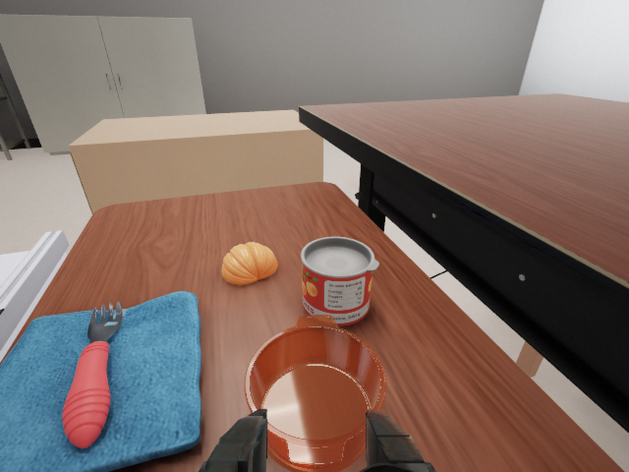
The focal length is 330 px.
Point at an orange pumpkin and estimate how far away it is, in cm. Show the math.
Location: (257, 255)
Endpoints: (222, 271), (273, 253)
Size in the image = √((273 - 222)² + (271 - 253)²) = 54 px
Actual size ≈ 5.7 cm
Depth = focal length × actual size / size in the image = 330 × 5.7 / 54 = 34.8 cm
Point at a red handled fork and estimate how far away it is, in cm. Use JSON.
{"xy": [91, 372], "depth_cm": 21.9}
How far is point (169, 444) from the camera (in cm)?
19.5
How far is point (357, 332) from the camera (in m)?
0.29
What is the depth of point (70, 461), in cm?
18.7
